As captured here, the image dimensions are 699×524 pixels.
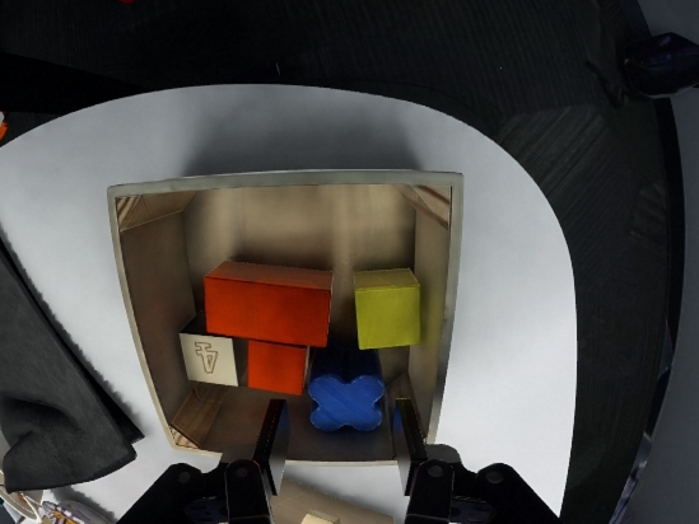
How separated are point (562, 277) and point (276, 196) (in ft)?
0.564

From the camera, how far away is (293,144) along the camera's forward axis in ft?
0.525

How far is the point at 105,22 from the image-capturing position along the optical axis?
715 millimetres

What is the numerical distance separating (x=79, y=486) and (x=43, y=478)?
13.4 centimetres

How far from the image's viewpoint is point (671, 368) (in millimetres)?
1003

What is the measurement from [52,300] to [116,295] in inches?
2.82

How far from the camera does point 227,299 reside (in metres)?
0.147

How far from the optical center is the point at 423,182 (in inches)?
4.18

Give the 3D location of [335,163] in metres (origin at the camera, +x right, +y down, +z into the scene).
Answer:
(-0.007, -0.049, 0.163)

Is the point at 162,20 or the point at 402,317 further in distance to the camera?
the point at 162,20

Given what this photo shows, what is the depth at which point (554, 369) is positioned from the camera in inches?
7.82

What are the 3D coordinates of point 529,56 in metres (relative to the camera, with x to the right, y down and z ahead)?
(0.531, -0.602, 0.775)

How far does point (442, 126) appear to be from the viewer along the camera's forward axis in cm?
15.8

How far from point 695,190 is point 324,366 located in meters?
1.383

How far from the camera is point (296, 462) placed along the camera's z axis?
5.49 inches

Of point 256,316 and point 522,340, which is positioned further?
point 522,340

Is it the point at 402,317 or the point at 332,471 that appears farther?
the point at 332,471

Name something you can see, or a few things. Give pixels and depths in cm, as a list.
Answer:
- blue clover block (332, 384): 14.9 cm
- long red block (234, 295): 14.7 cm
- small red block (274, 361): 15.6 cm
- wooden cube block (219, 366): 15.6 cm
- small yellow block (392, 289): 14.6 cm
- black cloth (31, 369): 19.5 cm
